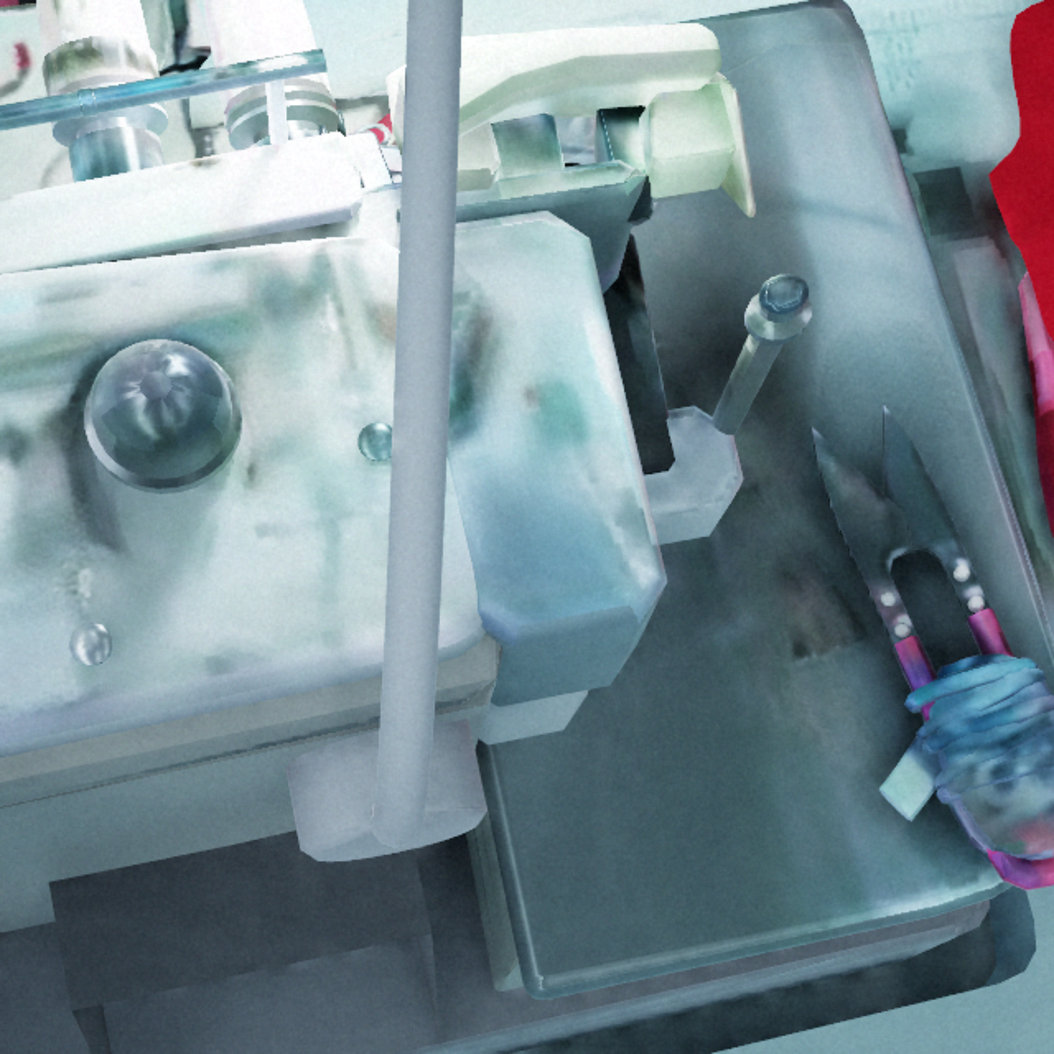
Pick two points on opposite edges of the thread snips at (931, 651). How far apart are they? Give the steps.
True size ~ 10.5 cm
Edges: (854, 466), (1031, 889)
Size in the image = sqrt((1031 - 854)**2 + (889 - 466)**2) = 459 px
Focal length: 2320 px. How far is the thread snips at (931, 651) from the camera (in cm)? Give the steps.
Depth = focal length * true size / size in the image = 2320 * 10.5 / 459 = 53.1 cm
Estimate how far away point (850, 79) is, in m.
0.574
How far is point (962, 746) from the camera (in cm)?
51.5
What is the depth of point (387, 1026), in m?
0.554
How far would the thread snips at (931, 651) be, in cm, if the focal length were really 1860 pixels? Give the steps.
Depth = focal length * true size / size in the image = 1860 * 10.5 / 459 = 42.5 cm
